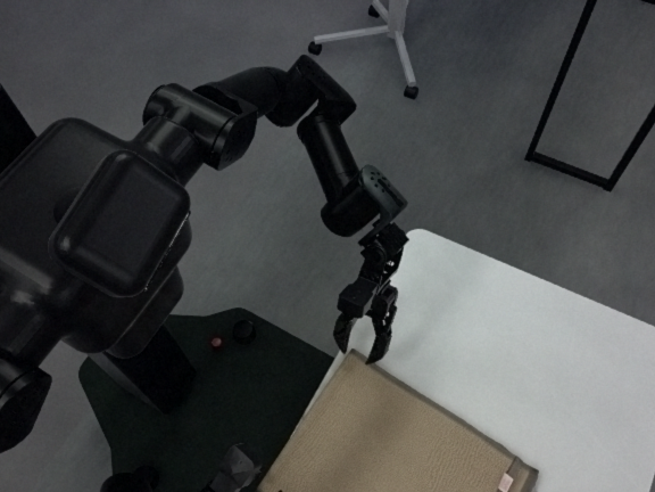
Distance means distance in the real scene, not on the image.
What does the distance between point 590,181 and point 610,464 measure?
4.895ft

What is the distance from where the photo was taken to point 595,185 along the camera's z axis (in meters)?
2.407

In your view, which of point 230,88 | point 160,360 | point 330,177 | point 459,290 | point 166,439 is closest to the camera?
point 230,88

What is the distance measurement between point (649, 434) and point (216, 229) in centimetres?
161.8

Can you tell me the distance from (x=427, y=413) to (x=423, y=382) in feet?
0.216

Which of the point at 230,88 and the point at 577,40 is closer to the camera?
the point at 230,88

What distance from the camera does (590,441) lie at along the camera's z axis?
1158 mm

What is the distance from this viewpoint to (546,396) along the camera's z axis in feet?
3.942

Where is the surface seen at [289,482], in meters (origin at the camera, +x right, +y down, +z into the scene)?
(-0.071, 0.436, 1.131)

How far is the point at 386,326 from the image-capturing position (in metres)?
1.137

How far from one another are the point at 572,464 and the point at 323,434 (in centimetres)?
45.2

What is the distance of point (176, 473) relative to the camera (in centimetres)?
159.9

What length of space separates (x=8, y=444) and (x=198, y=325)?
109.7cm

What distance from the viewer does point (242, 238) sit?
2328 mm

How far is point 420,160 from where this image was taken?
2491 mm

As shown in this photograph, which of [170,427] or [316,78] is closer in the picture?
[316,78]

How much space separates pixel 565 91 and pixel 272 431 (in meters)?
1.907

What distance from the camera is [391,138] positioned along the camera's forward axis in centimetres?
255.2

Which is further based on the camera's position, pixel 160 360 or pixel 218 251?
pixel 218 251

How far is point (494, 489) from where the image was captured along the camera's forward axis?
1.114 m

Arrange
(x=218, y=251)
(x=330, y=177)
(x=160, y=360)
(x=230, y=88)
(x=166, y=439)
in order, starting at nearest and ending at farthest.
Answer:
1. (x=230, y=88)
2. (x=330, y=177)
3. (x=160, y=360)
4. (x=166, y=439)
5. (x=218, y=251)

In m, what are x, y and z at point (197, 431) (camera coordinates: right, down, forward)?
(-0.355, 0.504, 1.653)

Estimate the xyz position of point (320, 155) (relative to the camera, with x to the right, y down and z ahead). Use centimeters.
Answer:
(-1.4, -16.3, 110.4)
